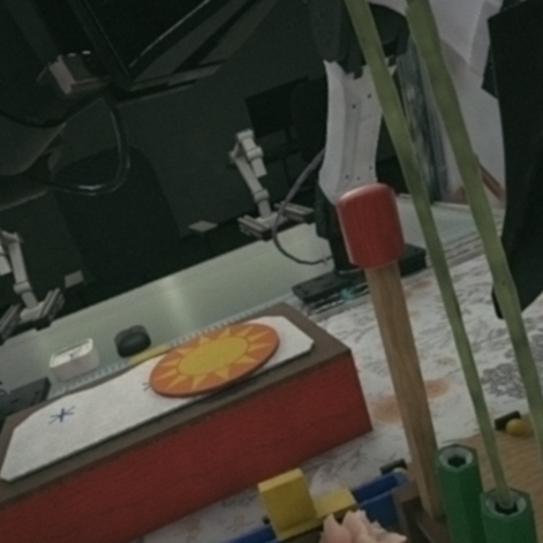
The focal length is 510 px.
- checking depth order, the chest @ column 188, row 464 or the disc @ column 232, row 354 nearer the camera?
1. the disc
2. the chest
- 2
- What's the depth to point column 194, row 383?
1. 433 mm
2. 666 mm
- 1
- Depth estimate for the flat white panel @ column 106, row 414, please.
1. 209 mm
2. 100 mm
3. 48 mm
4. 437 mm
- 4
